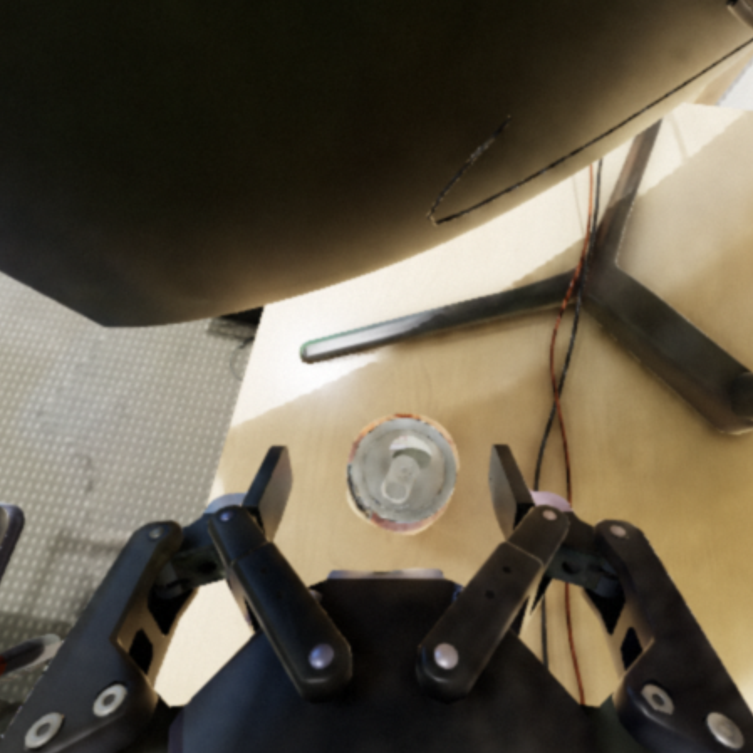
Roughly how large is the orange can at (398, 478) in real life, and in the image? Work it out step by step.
Real size ≈ 6.3 cm
Edges: (386, 529), (415, 414)
Apparent size = sqrt((415 - 386)^2 + (529 - 414)^2) = 119 px
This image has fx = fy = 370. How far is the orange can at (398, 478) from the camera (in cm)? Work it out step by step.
Distance = focal length * real size / apparent size = 370 * 6.3 / 119 = 19.6 cm
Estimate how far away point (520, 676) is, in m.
0.080
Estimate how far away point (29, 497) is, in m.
1.043
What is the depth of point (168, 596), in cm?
11.4
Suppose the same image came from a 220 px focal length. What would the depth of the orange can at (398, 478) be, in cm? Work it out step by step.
Distance = focal length * real size / apparent size = 220 * 6.3 / 119 = 11.6 cm
